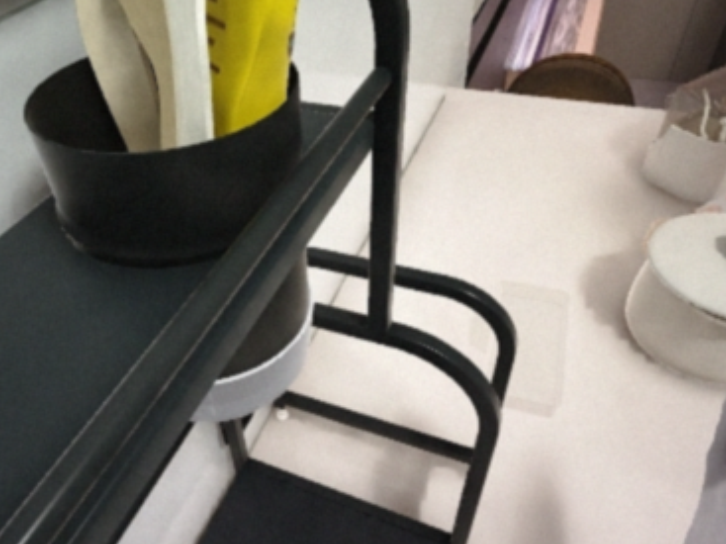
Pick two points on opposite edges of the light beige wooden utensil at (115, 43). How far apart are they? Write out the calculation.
True size ≈ 1.7 cm
Edge pixels: (89, 55), (138, 35)
Size in the image = √((138 − 89)² + (55 − 35)²) = 53 px
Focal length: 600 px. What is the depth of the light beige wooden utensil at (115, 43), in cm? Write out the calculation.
Depth = focal length × true size / size in the image = 600 × 1.7 / 53 = 19.2 cm
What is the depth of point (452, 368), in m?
0.29
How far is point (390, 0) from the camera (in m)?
0.19
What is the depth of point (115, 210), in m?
0.16
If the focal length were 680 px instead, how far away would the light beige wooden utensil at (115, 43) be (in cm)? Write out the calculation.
Depth = focal length × true size / size in the image = 680 × 1.7 / 53 = 21.8 cm
